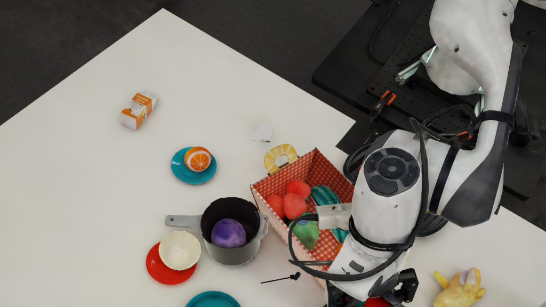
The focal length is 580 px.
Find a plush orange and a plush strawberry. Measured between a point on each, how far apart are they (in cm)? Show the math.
Plush orange: pixel (195, 156), depth ≈ 122.0 cm
Plush strawberry: pixel (294, 204), depth ≈ 115.9 cm
Gap across the image ≈ 22.9 cm
Depth gap = 122.0 − 115.9 = 6.1 cm
Total distance = √(gap across the image² + depth gap²) = √(22.9² + 6.1²) = 23.7 cm
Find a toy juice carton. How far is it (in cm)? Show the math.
Position in the image: (140, 100)
Edges: (129, 102), (147, 116)
Apparent span = √((147 − 129)² + (116 − 102)²) = 23 px
Physical span ≈ 5.4 cm
Distance from the camera = focal length × physical span ÷ apparent span = 580 × 5.4 ÷ 23 = 136.2 cm
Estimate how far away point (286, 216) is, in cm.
117.2
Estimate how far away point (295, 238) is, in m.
1.082
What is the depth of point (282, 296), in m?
1.115
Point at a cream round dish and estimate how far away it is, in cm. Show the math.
Position in the image: (179, 252)
Edges: (158, 250), (201, 250)
Apparent span = 201 − 158 = 43 px
Physical span ≈ 7.9 cm
Distance from the camera = focal length × physical span ÷ apparent span = 580 × 7.9 ÷ 43 = 106.6 cm
